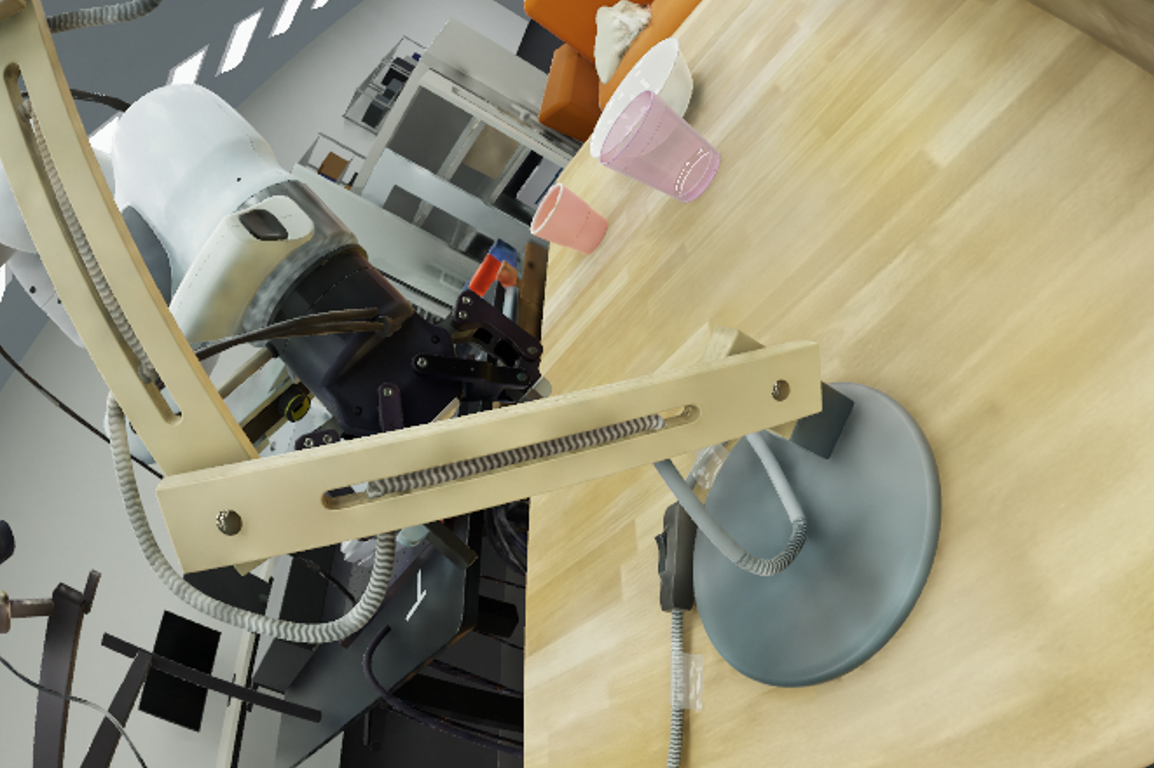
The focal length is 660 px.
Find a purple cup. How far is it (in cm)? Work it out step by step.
Location: (686, 156)
Edge pixels: (646, 184), (680, 116)
Size in the image = sqrt((680 - 646)**2 + (184 - 116)**2) = 76 px
True size ~ 6.4 cm
Depth = focal length * true size / size in the image = 660 * 6.4 / 76 = 55.6 cm
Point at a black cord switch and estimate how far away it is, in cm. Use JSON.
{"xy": [685, 534], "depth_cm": 35.0}
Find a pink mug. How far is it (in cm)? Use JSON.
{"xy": [566, 213], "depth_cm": 66.6}
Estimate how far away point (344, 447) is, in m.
0.185
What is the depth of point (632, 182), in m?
0.702
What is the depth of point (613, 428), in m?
0.227
